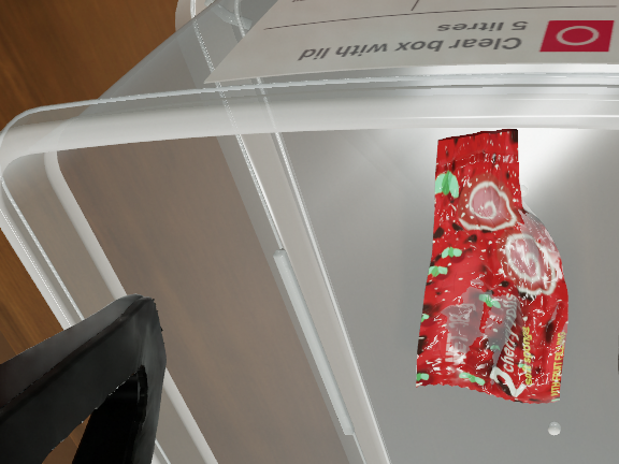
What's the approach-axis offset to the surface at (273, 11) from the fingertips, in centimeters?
8.5
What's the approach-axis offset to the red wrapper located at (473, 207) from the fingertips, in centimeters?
12.5
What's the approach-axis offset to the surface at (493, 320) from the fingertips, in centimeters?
13.9
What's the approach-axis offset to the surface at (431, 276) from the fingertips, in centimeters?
13.5
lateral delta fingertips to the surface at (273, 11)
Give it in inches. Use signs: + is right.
-1.1
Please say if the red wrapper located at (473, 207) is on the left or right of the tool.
right
